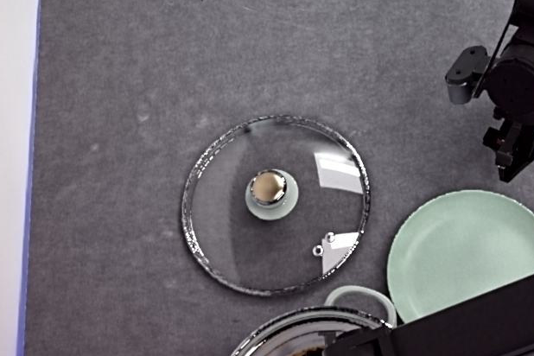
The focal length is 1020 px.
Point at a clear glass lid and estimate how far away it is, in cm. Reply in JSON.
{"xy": [267, 211], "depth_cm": 123.3}
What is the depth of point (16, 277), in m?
1.285
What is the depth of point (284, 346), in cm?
110.5
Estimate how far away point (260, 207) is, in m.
1.236
